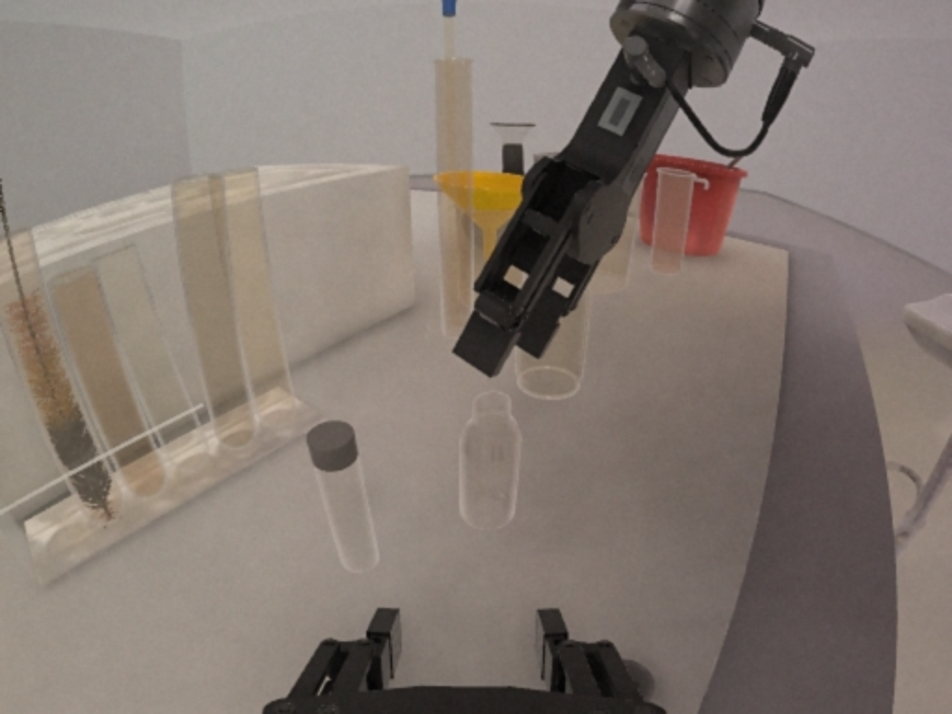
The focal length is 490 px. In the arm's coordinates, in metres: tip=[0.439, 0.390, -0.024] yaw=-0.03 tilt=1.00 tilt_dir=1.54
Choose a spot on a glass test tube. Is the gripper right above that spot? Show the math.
Glass test tube: pixel (106, 365)
Spot straight below the gripper: (469, 685)
Offset right in the picture ≈ -0.191 m
Offset up in the picture ≈ 0.094 m
Picture right, in the arm's axes = (cos(yaw), sin(yaw)) = (cos(-0.03), sin(-0.03)) = (1.000, -0.030)
Picture up, in the arm's axes = (-sin(yaw), cos(yaw)) = (0.030, 1.000)
Move = offset right * picture right + offset up * picture up = -0.191 * (1.000, -0.030) + 0.094 * (0.030, 1.000) = (-0.188, 0.100) m
Goal = tip + move = (0.439, 0.390) + (-0.188, 0.100) = (0.251, 0.490) m
Distance to move = sqrt((-0.188)^2 + 0.100^2) = 0.213 m
Lined up (within 0.02 m)? 0.213 >= 0.02, so no
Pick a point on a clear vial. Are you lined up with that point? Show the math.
Clear vial: pixel (346, 534)
Spot straight below the gripper: (469, 685)
Offset right in the picture ≈ -0.056 m
Offset up in the picture ≈ 0.057 m
Picture right, in the arm's axes = (cos(yaw), sin(yaw)) = (cos(-0.03), sin(-0.03)) = (1.000, -0.030)
Picture up, in the arm's axes = (-sin(yaw), cos(yaw)) = (0.030, 1.000)
Move = offset right * picture right + offset up * picture up = -0.056 * (1.000, -0.030) + 0.057 * (0.030, 1.000) = (-0.054, 0.059) m
Goal = tip + move = (0.439, 0.390) + (-0.054, 0.059) = (0.385, 0.449) m
Distance to move = sqrt((-0.054)^2 + 0.059^2) = 0.080 m
Lined up (within 0.02 m)? 0.080 >= 0.02, so no
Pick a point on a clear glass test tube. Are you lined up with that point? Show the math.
Clear glass test tube: pixel (207, 235)
Spot straight below the gripper: (469, 685)
Offset right in the picture ≈ -0.137 m
Offset up in the picture ≈ 0.142 m
Picture right, in the arm's axes = (cos(yaw), sin(yaw)) = (cos(-0.03), sin(-0.03)) = (1.000, -0.030)
Picture up, in the arm's axes = (-sin(yaw), cos(yaw)) = (0.030, 1.000)
Move = offset right * picture right + offset up * picture up = -0.137 * (1.000, -0.030) + 0.142 * (0.030, 1.000) = (-0.133, 0.146) m
Goal = tip + move = (0.439, 0.390) + (-0.133, 0.146) = (0.306, 0.536) m
Distance to move = sqrt((-0.133)^2 + 0.146^2) = 0.197 m
Lined up (within 0.02 m)? 0.197 >= 0.02, so no
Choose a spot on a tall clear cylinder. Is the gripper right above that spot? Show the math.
Tall clear cylinder: pixel (450, 218)
Spot straight below the gripper: (469, 685)
Offset right in the picture ≈ -0.017 m
Offset up in the picture ≈ 0.322 m
Picture right, in the arm's axes = (cos(yaw), sin(yaw)) = (cos(-0.03), sin(-0.03)) = (1.000, -0.030)
Picture up, in the arm's axes = (-sin(yaw), cos(yaw)) = (0.030, 1.000)
Move = offset right * picture right + offset up * picture up = -0.017 * (1.000, -0.030) + 0.322 * (0.030, 1.000) = (-0.007, 0.323) m
Goal = tip + move = (0.439, 0.390) + (-0.007, 0.323) = (0.432, 0.713) m
Distance to move = sqrt((-0.007)^2 + 0.323^2) = 0.323 m
Lined up (within 0.02 m)? 0.323 >= 0.02, so no
